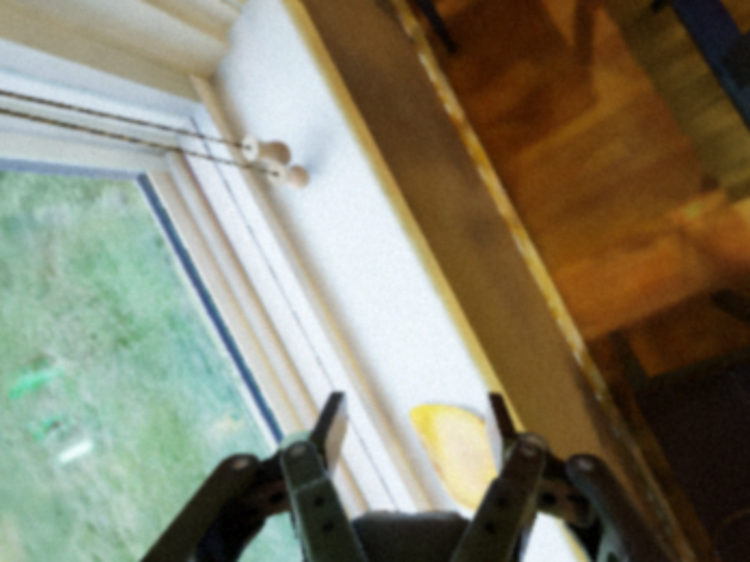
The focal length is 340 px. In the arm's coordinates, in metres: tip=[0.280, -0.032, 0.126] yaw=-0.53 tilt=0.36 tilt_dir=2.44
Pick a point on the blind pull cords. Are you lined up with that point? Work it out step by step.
Blind pull cords: at (257, 147)
Spot straight below the gripper: (455, 346)
Gap right in the image ≈ -0.125 m
Gap up in the image ≈ 0.138 m
Image right, in the arm's axes = (cos(yaw), sin(yaw)) = (cos(-0.53), sin(-0.53)) = (0.863, -0.506)
Image up, in the arm's axes = (-sin(yaw), cos(yaw)) = (0.506, 0.863)
Move = gap right * image right + gap up * image up = -0.125 * (0.863, -0.506) + 0.138 * (0.506, 0.863) = (-0.038, 0.182) m
New position = tip + move = (0.280, -0.032) + (-0.038, 0.182) = (0.242, 0.150) m
Length of the move = sqrt((-0.038)^2 + 0.182^2) = 0.186 m
Lined up (within 0.02 m)? 0.186 >= 0.02, so no
